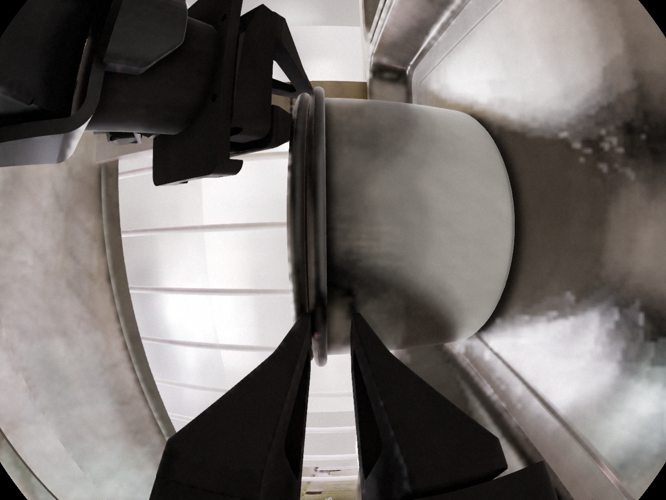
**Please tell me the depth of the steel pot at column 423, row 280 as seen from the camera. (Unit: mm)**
Maybe 106 mm.

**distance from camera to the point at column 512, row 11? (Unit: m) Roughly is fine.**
0.07 m.

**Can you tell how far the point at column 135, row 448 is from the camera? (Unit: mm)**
It's roughly 291 mm from the lens.

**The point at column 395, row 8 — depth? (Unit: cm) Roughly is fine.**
Looks like 14 cm.

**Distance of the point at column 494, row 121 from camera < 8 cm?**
no

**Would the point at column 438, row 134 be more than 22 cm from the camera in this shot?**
no

